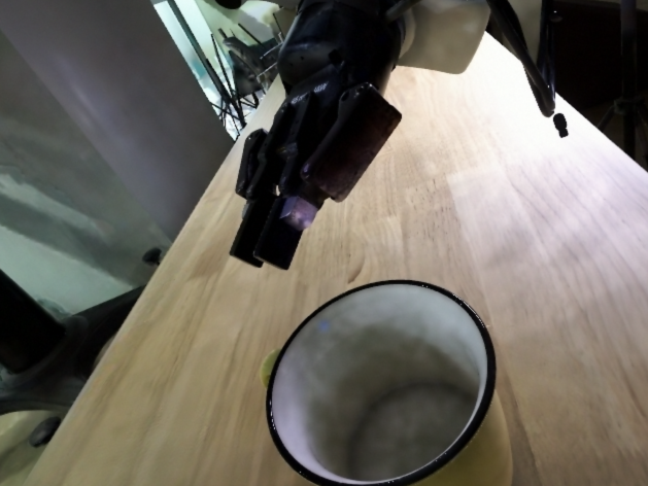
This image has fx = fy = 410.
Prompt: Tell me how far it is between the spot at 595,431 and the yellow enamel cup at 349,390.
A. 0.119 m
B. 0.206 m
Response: A.

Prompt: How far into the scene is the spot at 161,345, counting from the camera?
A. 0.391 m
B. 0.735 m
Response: A.

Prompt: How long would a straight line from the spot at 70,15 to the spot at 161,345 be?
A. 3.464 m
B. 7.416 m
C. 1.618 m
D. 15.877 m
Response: C.

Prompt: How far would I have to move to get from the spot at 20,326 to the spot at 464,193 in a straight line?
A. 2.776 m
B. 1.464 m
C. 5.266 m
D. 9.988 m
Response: B.

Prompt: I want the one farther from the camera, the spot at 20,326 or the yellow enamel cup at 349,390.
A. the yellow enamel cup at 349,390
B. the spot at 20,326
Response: B.

